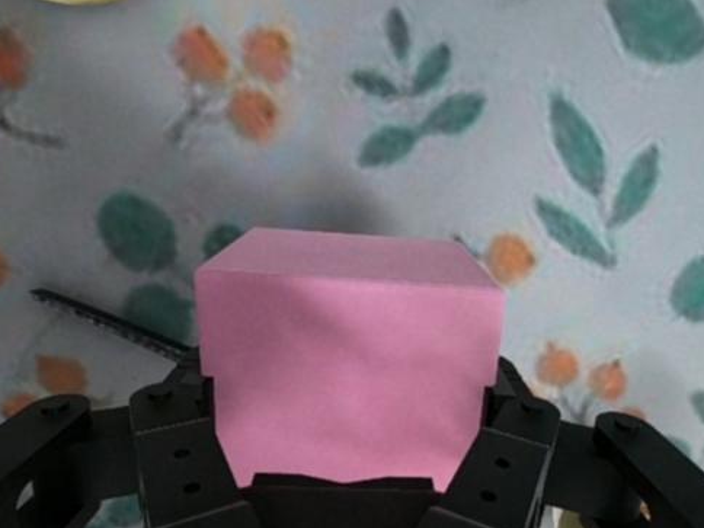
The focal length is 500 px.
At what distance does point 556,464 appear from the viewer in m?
0.10

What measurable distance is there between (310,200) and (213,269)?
111 millimetres

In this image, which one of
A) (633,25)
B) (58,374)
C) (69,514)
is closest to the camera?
(69,514)

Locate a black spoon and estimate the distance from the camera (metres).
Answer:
(57, 303), 0.225 metres

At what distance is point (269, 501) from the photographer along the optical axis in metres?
0.08

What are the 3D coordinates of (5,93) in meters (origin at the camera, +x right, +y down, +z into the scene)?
(-0.139, -0.068, 0.213)

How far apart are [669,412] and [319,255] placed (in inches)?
8.44

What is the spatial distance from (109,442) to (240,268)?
44 millimetres

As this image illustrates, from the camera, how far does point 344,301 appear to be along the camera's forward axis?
0.11 metres

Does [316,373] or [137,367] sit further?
[137,367]

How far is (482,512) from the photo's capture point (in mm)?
69

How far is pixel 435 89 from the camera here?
0.21 meters

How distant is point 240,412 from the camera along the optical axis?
0.12m

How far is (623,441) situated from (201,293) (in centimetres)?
9.4

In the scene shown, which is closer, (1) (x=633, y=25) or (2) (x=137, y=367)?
(1) (x=633, y=25)

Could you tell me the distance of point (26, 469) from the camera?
87mm

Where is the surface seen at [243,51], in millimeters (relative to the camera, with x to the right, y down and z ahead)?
(-43, -84, 205)

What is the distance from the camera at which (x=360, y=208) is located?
0.722 ft
